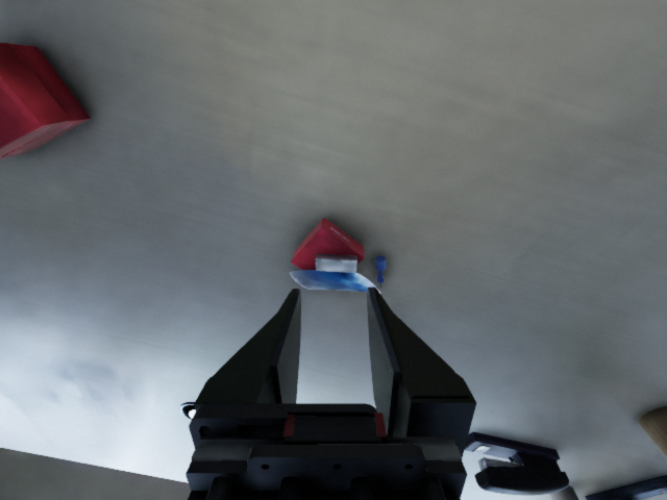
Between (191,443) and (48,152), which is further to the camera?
(191,443)

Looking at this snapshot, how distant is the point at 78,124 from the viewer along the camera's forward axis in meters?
0.173

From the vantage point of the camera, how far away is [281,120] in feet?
0.537

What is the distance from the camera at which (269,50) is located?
145 millimetres

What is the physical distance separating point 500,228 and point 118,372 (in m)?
0.468

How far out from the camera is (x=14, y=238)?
235 millimetres

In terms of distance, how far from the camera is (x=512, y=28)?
0.432ft

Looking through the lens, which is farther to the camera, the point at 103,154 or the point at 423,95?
the point at 103,154

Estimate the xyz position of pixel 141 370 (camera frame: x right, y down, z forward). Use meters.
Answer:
(-0.247, 0.155, 0.341)

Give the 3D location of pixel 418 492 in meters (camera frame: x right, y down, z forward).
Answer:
(0.025, 0.070, 0.077)

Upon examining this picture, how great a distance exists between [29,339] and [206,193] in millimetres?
340

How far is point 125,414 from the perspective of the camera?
16.45 inches

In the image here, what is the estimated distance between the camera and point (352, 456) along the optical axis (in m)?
0.073

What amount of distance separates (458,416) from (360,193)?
0.451 ft

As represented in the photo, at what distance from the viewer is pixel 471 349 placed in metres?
0.266

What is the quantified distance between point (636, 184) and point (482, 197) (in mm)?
91

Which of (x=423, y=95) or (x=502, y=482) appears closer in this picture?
(x=423, y=95)
